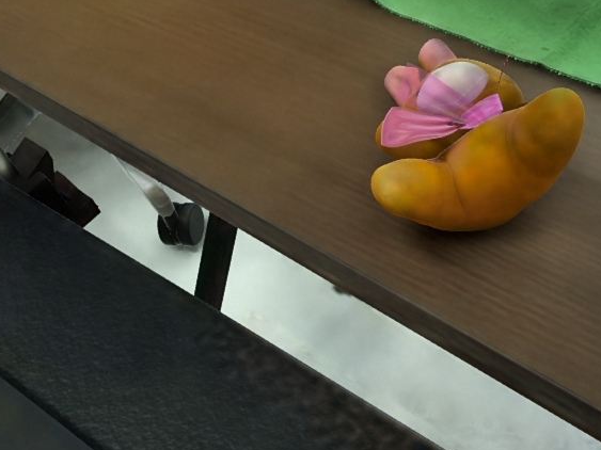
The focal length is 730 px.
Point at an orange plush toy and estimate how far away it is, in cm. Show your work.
Location: (461, 175)
Opposite edges: (383, 121), (567, 164)
Apparent span = sqrt((567 - 383)^2 + (164 - 121)^2) = 189 px
Actual span: about 5.2 cm
Depth = focal length * actual span / apparent span = 730 * 5.2 / 189 = 20.1 cm
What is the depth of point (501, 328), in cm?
19.5
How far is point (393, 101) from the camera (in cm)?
25.6
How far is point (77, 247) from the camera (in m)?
0.182
